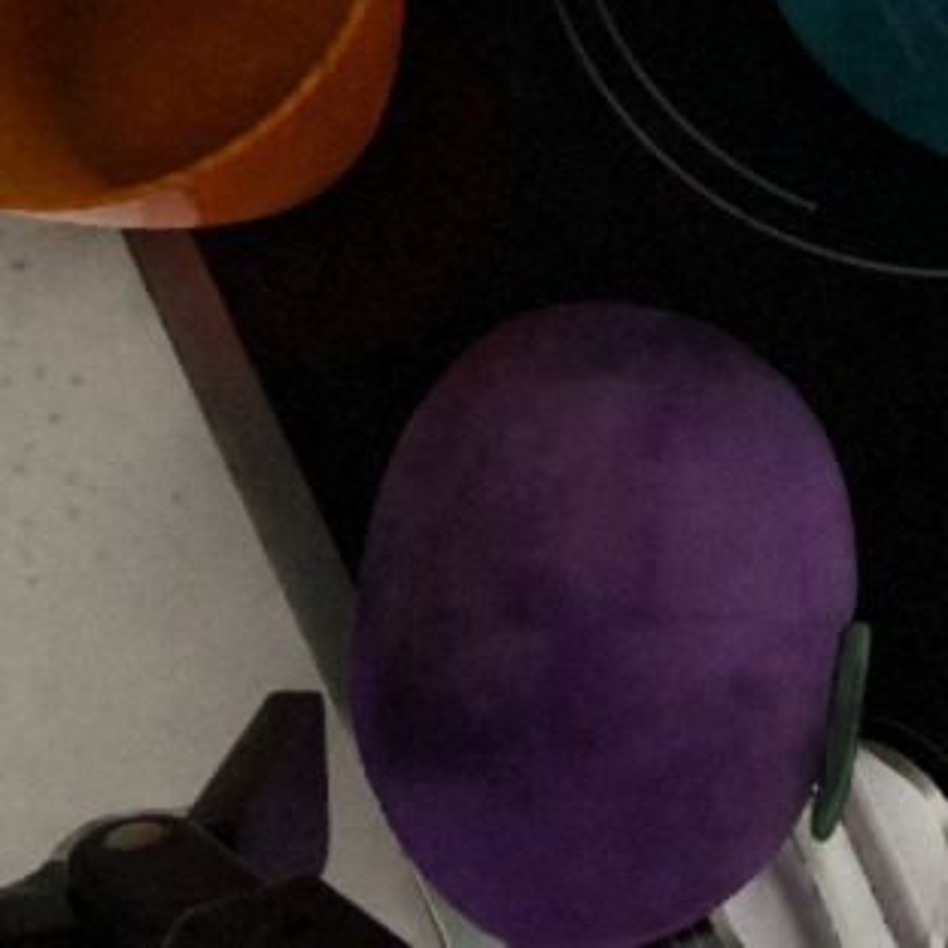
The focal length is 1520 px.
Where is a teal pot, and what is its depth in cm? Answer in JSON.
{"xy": [940, 89], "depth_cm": 20.6}
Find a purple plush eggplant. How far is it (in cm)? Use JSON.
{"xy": [569, 779], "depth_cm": 17.8}
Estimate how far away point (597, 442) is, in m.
0.186
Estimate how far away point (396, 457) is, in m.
0.207
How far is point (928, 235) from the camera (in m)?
0.248
